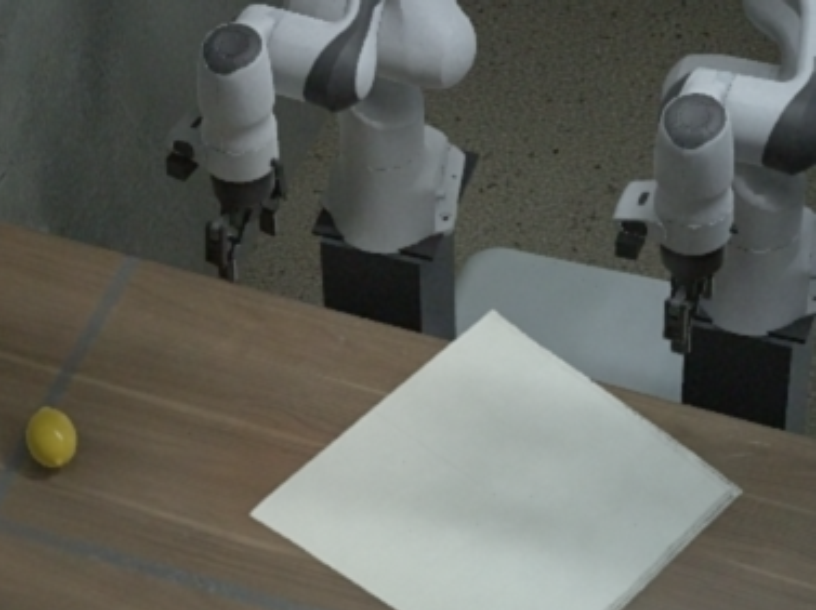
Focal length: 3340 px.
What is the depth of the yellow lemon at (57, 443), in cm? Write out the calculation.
Real size ≈ 6.9 cm
Edges: (32, 418), (71, 457)
Size in the image = √((71 - 32)² + (457 - 418)²) = 55 px
Depth = focal length × real size / size in the image = 3340 × 6.9 / 55 = 419.0 cm
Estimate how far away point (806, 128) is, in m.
3.69
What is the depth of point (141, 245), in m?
5.15
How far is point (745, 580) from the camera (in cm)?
401.8
